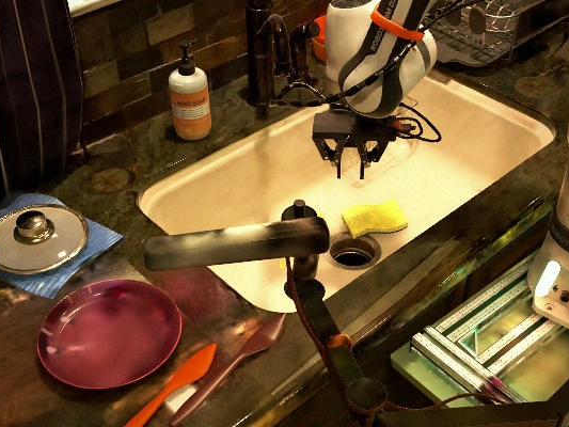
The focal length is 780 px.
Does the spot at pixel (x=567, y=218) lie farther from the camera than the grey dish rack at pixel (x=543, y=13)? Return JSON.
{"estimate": false}
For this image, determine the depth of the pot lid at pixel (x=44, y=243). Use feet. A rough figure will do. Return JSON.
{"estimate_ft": 4}
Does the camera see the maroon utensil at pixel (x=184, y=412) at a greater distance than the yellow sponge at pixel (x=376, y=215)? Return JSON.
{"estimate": false}
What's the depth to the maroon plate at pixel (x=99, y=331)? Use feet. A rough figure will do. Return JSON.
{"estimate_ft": 3}
